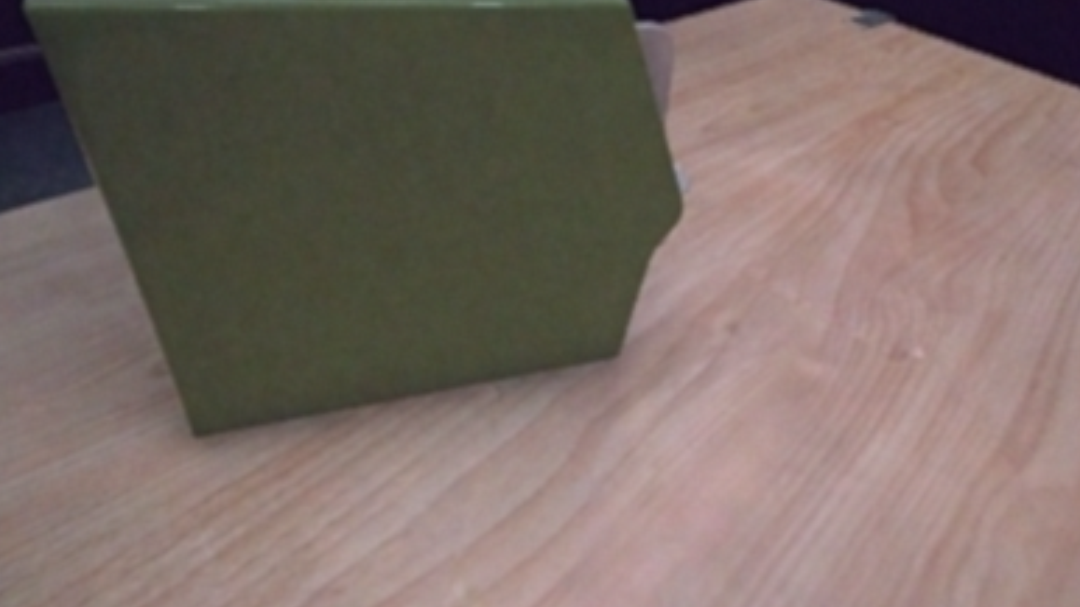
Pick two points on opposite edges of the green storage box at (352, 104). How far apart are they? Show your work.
True span ≈ 13.8 cm
Endpoints: (85, 156), (673, 43)
Span in pixels = sqrt((673 - 85)^2 + (156 - 43)^2) = 599 px
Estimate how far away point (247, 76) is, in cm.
15.0
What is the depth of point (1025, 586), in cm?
20.7
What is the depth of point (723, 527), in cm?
21.0
